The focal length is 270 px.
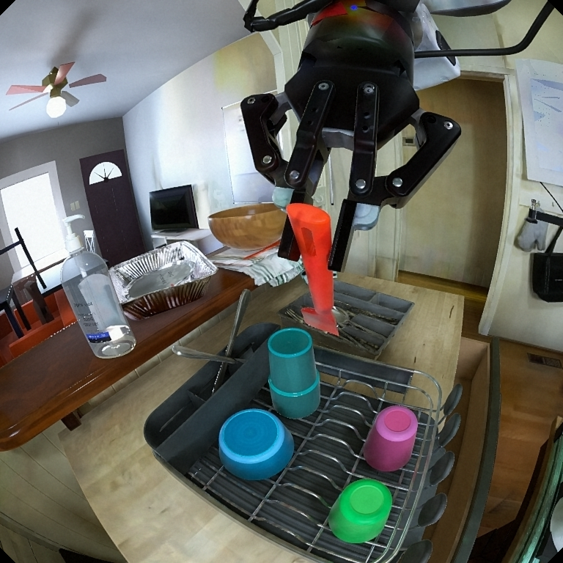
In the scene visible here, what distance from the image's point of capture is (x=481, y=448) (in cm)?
36.4

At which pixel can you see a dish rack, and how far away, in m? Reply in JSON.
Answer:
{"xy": [401, 383], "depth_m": 0.408}

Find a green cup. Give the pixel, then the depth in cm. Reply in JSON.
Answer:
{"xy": [367, 498], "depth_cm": 20.5}

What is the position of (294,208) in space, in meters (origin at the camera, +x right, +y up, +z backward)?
(0.005, 0.031, -0.110)

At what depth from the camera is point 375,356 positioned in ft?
1.81

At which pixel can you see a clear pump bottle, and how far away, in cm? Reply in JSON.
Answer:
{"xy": [94, 291], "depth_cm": 36.7}

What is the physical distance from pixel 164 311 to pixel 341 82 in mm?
562

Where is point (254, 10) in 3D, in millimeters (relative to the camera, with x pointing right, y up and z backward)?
(-13, 128, -79)

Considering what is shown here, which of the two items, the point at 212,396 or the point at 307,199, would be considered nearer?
the point at 307,199

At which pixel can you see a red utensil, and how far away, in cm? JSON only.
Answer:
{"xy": [308, 225], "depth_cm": 11.1}

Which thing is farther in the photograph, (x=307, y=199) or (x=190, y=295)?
(x=190, y=295)

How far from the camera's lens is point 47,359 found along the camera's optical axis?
16.09 inches

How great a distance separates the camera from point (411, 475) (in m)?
0.30

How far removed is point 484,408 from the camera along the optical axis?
44.6 cm

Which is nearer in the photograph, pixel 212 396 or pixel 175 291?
pixel 212 396

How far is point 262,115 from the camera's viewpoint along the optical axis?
137 mm

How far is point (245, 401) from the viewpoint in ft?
1.42

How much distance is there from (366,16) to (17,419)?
66.9 cm

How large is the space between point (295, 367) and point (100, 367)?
14.01 inches

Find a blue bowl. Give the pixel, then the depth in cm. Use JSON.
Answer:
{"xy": [269, 451], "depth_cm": 31.2}

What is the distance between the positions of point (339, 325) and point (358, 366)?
260 mm

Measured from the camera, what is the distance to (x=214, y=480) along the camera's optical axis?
12.70 inches
